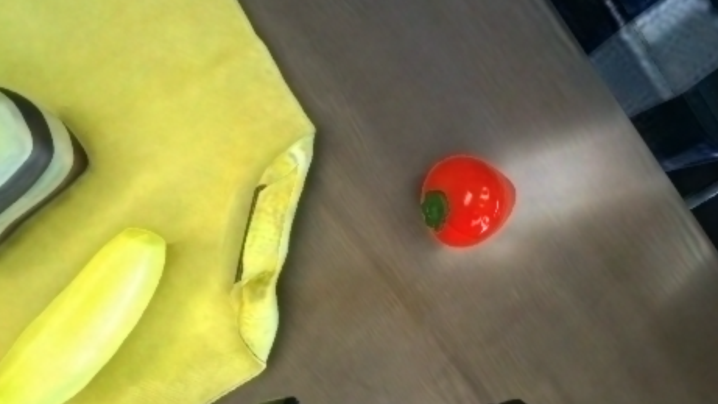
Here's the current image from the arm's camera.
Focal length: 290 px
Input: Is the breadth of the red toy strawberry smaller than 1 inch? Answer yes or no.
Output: No.
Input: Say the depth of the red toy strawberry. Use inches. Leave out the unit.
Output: 4.4
